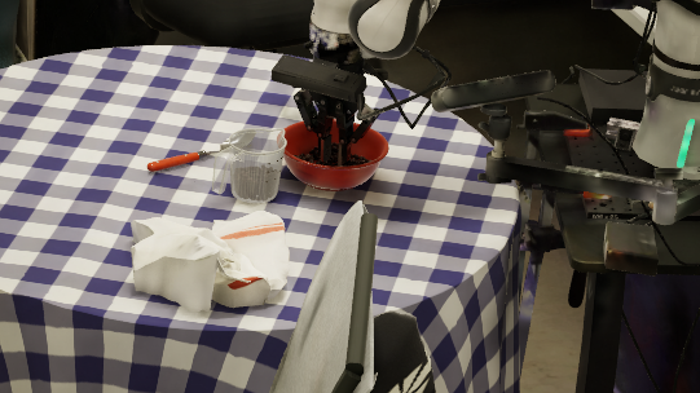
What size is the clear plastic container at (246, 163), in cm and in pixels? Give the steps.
True size ≈ 10.8 cm
Opposite edges: (241, 200), (255, 128)
Apparent size = √((255 - 241)² + (200 - 128)²) = 73 px
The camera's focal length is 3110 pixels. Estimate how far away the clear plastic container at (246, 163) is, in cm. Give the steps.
Depth = focal length · true size / apparent size = 3110 · 10.8 / 73 = 460.1 cm
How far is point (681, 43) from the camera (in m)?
4.396
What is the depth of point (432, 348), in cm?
424.2
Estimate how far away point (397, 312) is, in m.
3.450
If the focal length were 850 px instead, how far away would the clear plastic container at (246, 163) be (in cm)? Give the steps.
Depth = focal length · true size / apparent size = 850 · 10.8 / 73 = 125.8 cm
